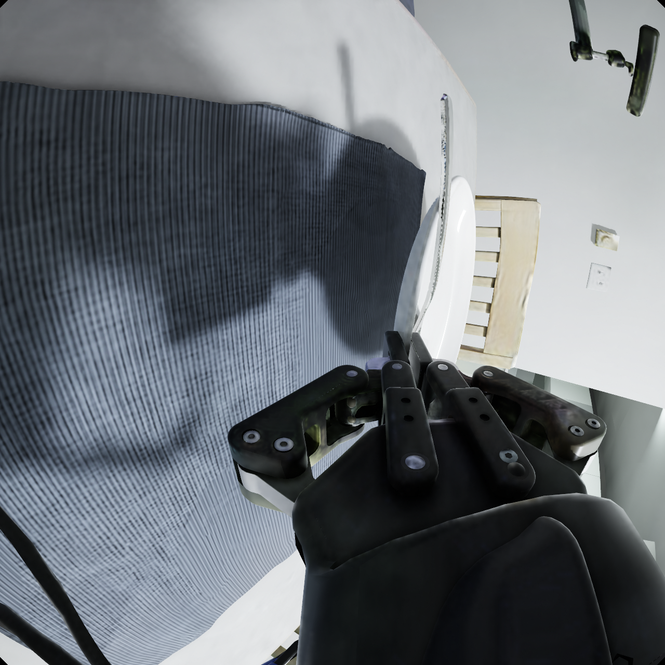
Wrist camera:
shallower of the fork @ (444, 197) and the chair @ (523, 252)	the fork
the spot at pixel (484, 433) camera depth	7.9 cm
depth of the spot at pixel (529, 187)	108.1 cm
